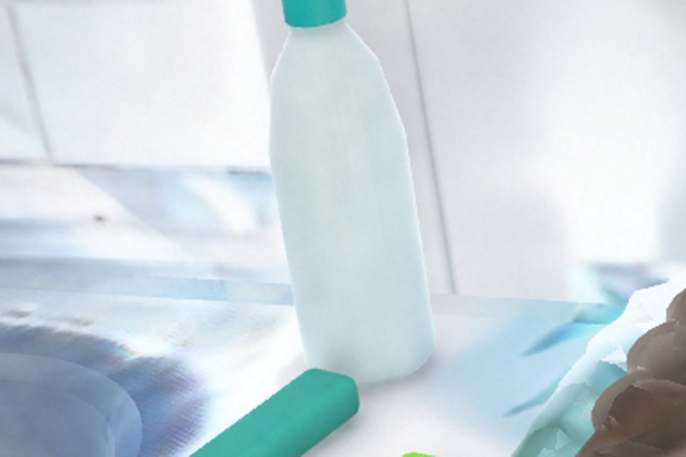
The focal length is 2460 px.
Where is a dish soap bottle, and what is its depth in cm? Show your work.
Location: (382, 278)
Opposite edges: (274, 190), (409, 170)
Apparent size = sqrt((409 - 274)**2 + (190 - 170)**2) = 136 px
Real size ~ 6.1 cm
Depth = focal length * real size / apparent size = 2460 * 6.1 / 136 = 110.3 cm
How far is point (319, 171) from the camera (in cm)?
106.9
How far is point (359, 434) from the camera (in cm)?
109.0
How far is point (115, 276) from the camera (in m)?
1.257
